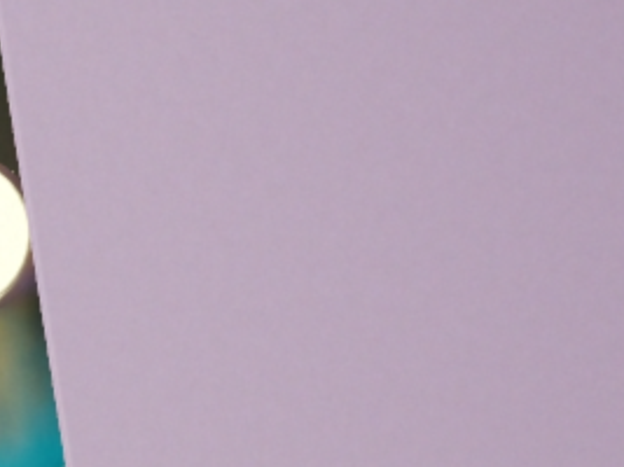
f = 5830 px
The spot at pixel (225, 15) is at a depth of 81.6 centimetres.
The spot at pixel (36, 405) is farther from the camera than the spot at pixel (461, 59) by 32.8 centimetres.
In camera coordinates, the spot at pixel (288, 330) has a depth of 80.5 centimetres.
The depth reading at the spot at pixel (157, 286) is 80.7 centimetres.
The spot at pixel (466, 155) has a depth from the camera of 81.1 centimetres.
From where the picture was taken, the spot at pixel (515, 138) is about 81.2 centimetres away.
